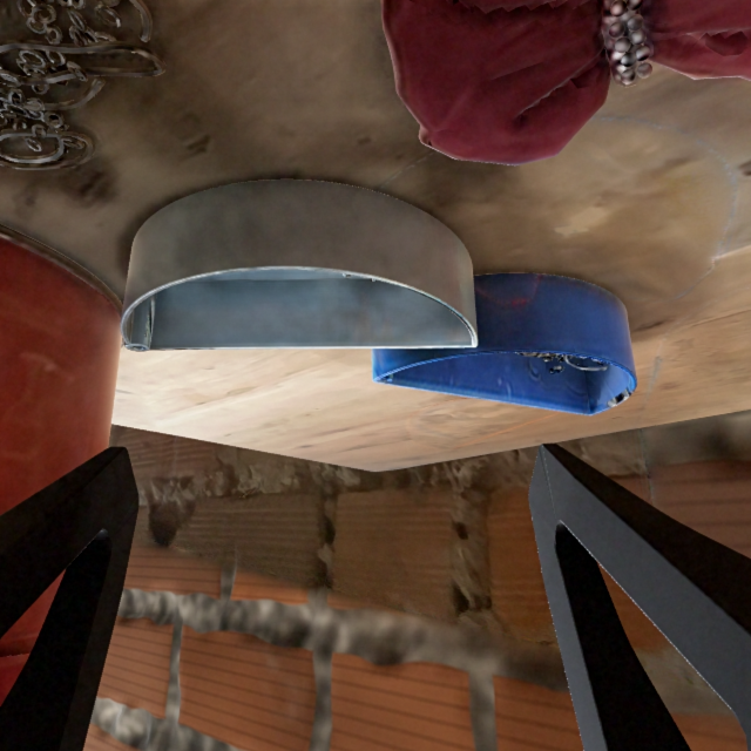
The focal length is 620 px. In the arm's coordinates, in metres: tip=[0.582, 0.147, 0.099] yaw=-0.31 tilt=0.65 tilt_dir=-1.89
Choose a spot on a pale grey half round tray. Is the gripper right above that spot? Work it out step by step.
Pale grey half round tray: at (257, 261)
Where the gripper would land: (340, 164)
Gap right in the image ≈ -0.017 m
Gap up in the image ≈ -0.003 m
Image right, in the arm's axes = (cos(yaw), sin(yaw)) = (cos(-0.31), sin(-0.31)) = (0.952, -0.305)
Image up, in the arm's axes = (-sin(yaw), cos(yaw)) = (0.305, 0.952)
Move = gap right × image right + gap up × image up = -0.017 × (0.952, -0.305) + (-0.003) × (0.305, 0.952) = (-0.017, 0.002) m
Goal = tip + move = (0.582, 0.147) + (-0.017, 0.002) = (0.565, 0.149) m
Length of the move = √((-0.017)² + 0.002²) = 0.017 m
Lined up (within 0.02 m)? 0.017 < 0.02, so yes
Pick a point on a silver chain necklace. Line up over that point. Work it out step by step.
Silver chain necklace: at (75, 17)
Where the gripper would land: (340, 164)
Gap right in the image ≈ -0.042 m
Gap up in the image ≈ 0.038 m
Image right, in the arm's axes = (cos(yaw), sin(yaw)) = (cos(-0.31), sin(-0.31)) = (0.952, -0.305)
Image up, in the arm's axes = (-sin(yaw), cos(yaw)) = (0.305, 0.952)
Move = gap right × image right + gap up × image up = -0.042 × (0.952, -0.305) + 0.038 × (0.305, 0.952) = (-0.028, 0.049) m
Goal = tip + move = (0.582, 0.147) + (-0.028, 0.049) = (0.554, 0.196) m
Length of the move = √((-0.028)² + 0.049²) = 0.056 m
Lined up before the move (within 0.02 m)? 0.056 ≥ 0.02, so no
